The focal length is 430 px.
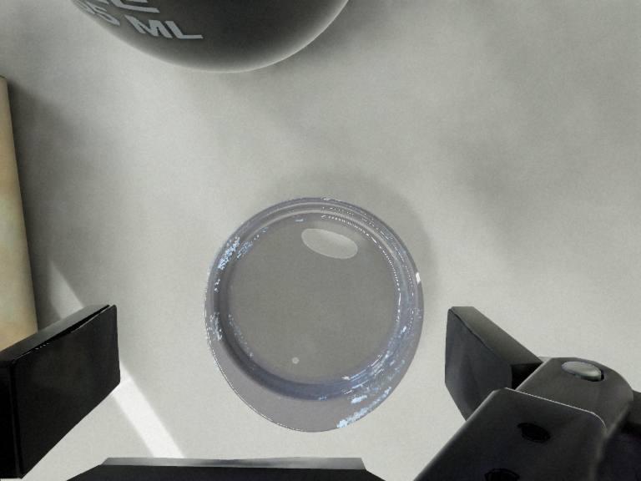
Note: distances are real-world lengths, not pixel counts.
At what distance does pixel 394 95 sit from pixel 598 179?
0.266ft

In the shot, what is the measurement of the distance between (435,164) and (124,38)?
0.106m

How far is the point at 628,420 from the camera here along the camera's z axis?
2.41 inches

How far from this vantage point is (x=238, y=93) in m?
0.153

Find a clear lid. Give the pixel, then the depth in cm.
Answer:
(250, 278), 15.3 cm

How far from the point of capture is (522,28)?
0.149 metres

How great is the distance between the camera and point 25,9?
0.492ft

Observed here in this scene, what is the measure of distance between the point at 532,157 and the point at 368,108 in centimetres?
6.2

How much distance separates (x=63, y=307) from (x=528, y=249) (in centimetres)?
17.8

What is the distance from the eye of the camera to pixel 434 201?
157 millimetres

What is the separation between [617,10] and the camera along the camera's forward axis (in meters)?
0.148

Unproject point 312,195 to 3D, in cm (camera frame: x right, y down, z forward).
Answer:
(-0.3, -1.7, 15.7)

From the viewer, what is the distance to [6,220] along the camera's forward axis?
149 mm

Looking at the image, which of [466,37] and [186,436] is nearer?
[466,37]

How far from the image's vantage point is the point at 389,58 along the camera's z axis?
0.495 ft

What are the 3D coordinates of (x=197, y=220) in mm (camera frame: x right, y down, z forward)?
(-46, -8, 159)
